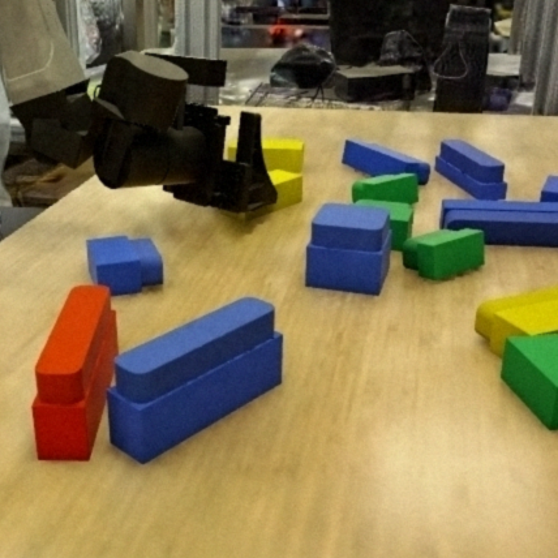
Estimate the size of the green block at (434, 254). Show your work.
Physical size ≈ 7.4 cm
Endpoints: (403, 264), (483, 241)
Apparent size = √((483 - 403)² + (264 - 241)²) = 83 px
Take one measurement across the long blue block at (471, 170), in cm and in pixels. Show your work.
Physical size ≈ 5.1 cm
Endpoints: (462, 189), (483, 151)
Apparent size = √((483 - 462)² + (189 - 151)²) = 43 px
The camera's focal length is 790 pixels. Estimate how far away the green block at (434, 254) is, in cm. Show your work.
Distance from the camera = focal length · physical size / apparent size = 790 · 7.4 / 83 = 70.4 cm
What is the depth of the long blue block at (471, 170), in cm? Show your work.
Distance from the camera = focal length · physical size / apparent size = 790 · 5.1 / 43 = 93.7 cm
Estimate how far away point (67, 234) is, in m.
0.83
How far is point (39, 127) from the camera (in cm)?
73.4
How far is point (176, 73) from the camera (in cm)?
70.9
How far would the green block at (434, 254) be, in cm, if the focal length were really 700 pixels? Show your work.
Distance from the camera = focal length · physical size / apparent size = 700 · 7.4 / 83 = 62.4 cm
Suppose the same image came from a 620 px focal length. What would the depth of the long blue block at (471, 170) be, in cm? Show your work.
Distance from the camera = focal length · physical size / apparent size = 620 · 5.1 / 43 = 73.5 cm
